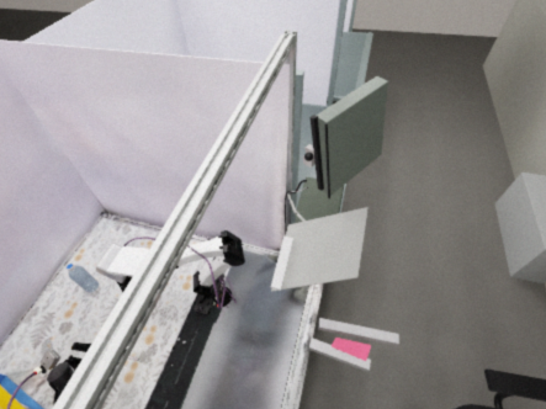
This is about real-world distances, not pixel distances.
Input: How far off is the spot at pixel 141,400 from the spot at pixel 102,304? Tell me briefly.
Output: Estimated: 0.45 metres.
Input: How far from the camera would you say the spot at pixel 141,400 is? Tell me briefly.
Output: It's about 1.13 metres away.
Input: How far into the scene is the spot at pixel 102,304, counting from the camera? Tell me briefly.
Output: It's about 1.35 metres away.
